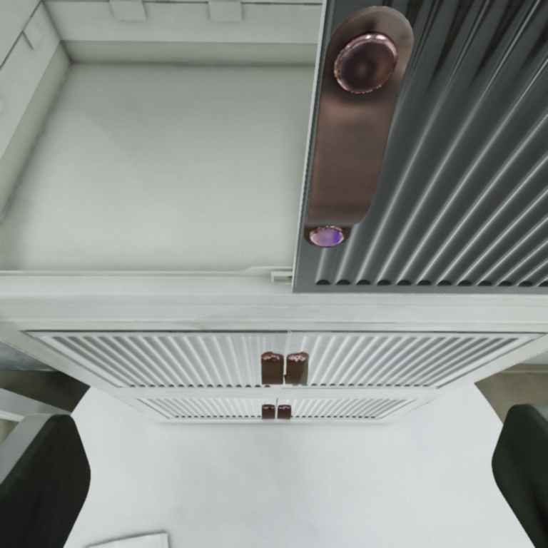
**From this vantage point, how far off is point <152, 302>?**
22.2 centimeters

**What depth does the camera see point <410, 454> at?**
69.3 centimeters

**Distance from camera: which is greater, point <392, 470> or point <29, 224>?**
Point <392, 470>

